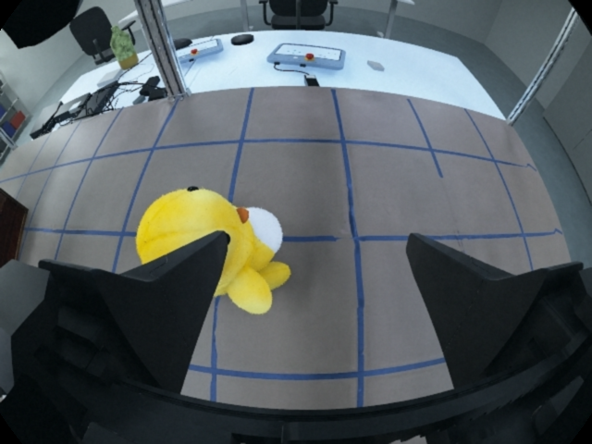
Find the distance between the spot at (166,283) and the camera. Report lengths in meters. Answer in JSON.
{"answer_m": 0.063}
Quick one: depth of the spot at (405,269), in meters? Answer in JSON.
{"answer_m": 0.407}
Camera-wise, the bottle near (125,55) or the spot at (135,207), which is closer? Answer in JSON.
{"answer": "spot at (135,207)"}
checking depth order, the spot at (503,209) or the spot at (229,386) nearer the camera? Answer in JSON.
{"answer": "spot at (229,386)"}
Estimate the distance that separates the spot at (229,386) and the bottle near (125,55). Report lengths in meters. Answer in JSON.
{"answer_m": 1.532}
